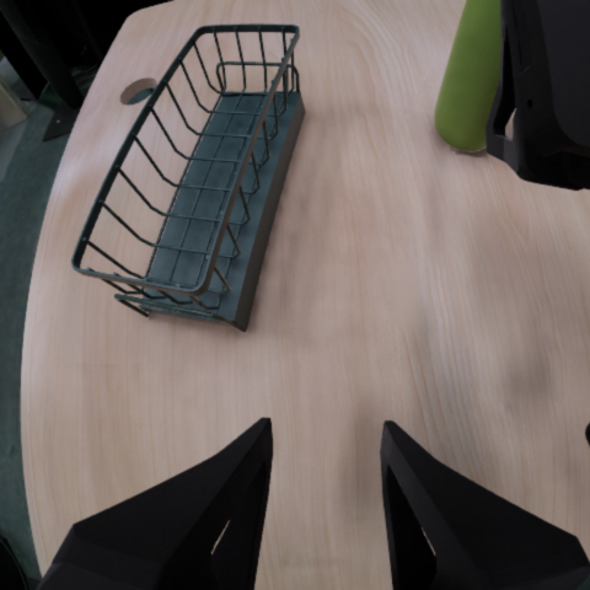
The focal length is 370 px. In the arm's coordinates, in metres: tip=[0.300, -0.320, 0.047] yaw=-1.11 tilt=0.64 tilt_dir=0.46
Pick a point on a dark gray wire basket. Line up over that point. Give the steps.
Dark gray wire basket: pixel (224, 181)
Spot straight below the gripper: (327, 419)
Gap right in the picture ≈ -0.092 m
Gap up in the picture ≈ 0.184 m
Picture right, in the arm's axes = (cos(yaw), sin(yaw)) = (cos(-1.11), sin(-1.11)) = (0.445, -0.896)
Picture up, in the arm's axes = (-sin(yaw), cos(yaw)) = (0.896, 0.445)
Move = gap right · picture right + gap up · picture up = -0.092 · (0.445, -0.896) + 0.184 · (0.896, 0.445) = (0.124, 0.164) m
New position = tip + move = (0.300, -0.320) + (0.124, 0.164) = (0.424, -0.156) m
Distance to move = √(0.124² + 0.164²) = 0.206 m
Lined up to begin with (within 0.02 m)? 0.206 ≥ 0.02, so no
